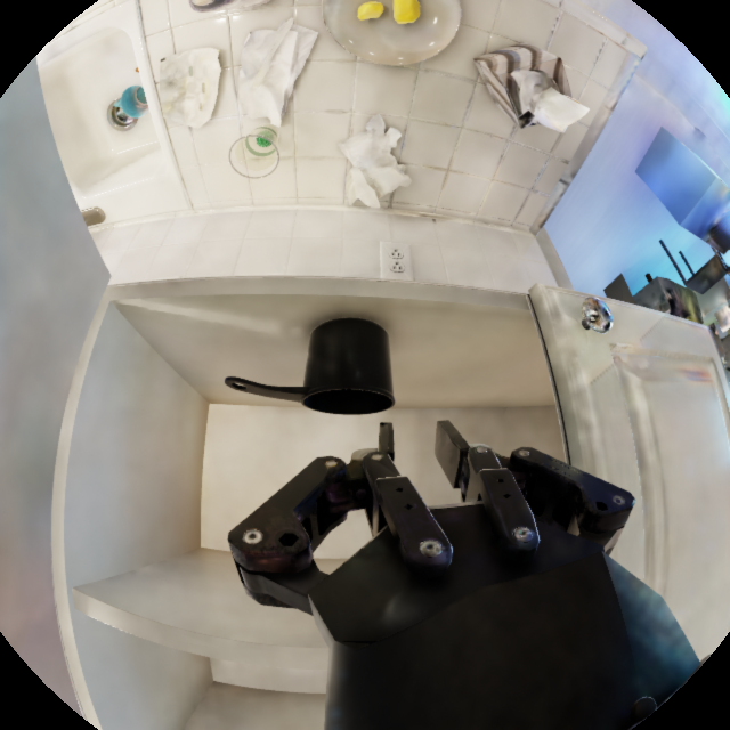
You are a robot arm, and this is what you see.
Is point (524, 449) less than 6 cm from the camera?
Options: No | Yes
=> No
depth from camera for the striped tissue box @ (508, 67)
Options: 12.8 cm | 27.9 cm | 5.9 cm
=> 27.9 cm
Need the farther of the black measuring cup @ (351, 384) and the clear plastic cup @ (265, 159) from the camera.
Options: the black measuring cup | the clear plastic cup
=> the clear plastic cup
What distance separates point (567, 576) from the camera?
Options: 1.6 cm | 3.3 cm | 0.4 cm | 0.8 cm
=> 3.3 cm
